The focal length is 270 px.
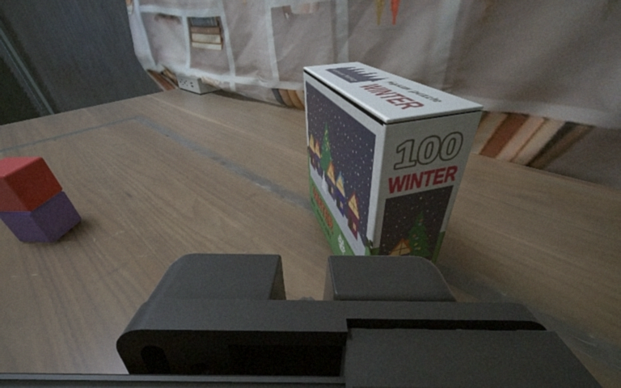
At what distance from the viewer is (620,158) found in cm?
32.0

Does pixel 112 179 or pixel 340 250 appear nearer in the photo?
pixel 340 250

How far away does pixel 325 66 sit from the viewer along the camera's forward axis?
240 millimetres

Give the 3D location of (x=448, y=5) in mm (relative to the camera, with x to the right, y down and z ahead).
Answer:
(186, -255, 370)

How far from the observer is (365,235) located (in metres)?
0.172

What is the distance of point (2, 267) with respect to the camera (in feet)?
0.879

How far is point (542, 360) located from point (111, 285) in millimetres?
300

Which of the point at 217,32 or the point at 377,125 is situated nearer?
the point at 377,125

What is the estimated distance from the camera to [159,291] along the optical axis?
0.141 ft

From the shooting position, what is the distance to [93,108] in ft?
2.428

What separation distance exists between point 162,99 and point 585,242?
0.920 m

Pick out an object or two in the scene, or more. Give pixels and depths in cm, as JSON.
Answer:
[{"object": "purple block", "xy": [47, 225], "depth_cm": 28.6}, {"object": "power outlet box", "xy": [187, 82], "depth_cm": 82.9}, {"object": "red block", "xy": [30, 191], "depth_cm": 26.9}]

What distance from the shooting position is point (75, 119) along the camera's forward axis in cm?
66.7

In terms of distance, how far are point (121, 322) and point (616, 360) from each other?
347 millimetres

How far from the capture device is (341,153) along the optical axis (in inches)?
7.36

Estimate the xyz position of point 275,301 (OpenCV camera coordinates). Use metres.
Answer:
(-0.005, 0.016, 0.040)

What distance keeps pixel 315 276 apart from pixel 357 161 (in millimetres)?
125

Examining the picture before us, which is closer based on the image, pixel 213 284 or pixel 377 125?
pixel 213 284
